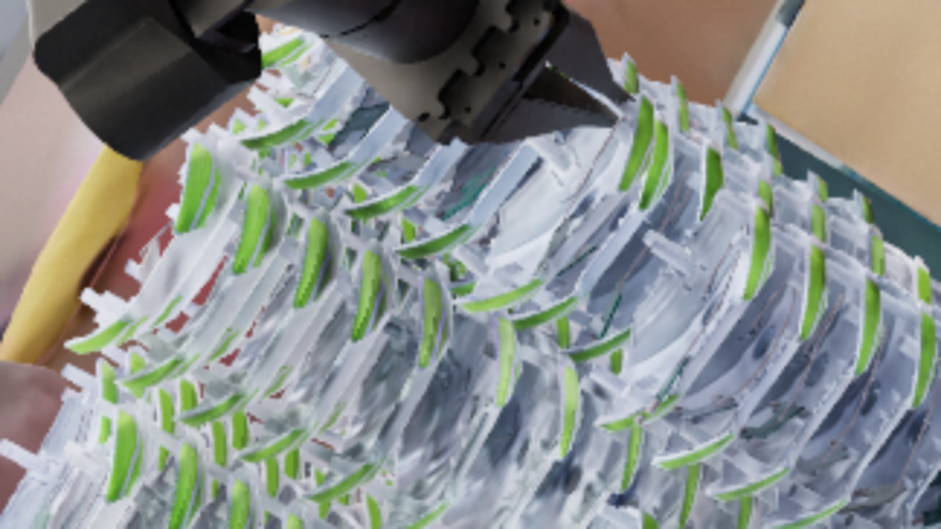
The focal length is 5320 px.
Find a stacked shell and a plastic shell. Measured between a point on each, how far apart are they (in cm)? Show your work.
Stacked shell: pixel (323, 257), depth ≈ 206.1 cm
Plastic shell: pixel (675, 341), depth ≈ 203.1 cm
Difference in the image plane ≈ 14.1 cm
Depth difference = 206.1 − 203.1 = 3.0 cm
Straight-line distance = √(difference in the image plane² + depth difference²) = √(14.1² + 3.0²) = 14.4 cm
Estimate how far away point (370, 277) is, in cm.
205.8
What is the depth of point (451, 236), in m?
2.070
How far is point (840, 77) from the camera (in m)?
2.321
